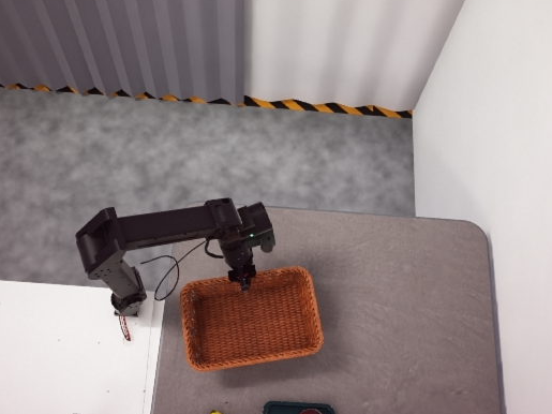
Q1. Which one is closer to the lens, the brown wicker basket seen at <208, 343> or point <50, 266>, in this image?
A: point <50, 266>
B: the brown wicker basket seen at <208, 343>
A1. B: the brown wicker basket seen at <208, 343>

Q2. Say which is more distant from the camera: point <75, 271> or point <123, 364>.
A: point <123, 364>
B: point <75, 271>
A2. B: point <75, 271>

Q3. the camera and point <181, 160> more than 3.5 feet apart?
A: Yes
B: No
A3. A: Yes

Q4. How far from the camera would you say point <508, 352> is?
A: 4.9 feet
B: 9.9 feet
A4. A: 4.9 feet

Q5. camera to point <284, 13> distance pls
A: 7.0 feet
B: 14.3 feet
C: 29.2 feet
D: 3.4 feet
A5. A: 7.0 feet

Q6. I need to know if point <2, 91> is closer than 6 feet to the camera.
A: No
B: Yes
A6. A: No

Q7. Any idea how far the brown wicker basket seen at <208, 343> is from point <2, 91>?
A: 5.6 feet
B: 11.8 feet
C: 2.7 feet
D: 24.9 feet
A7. A: 5.6 feet

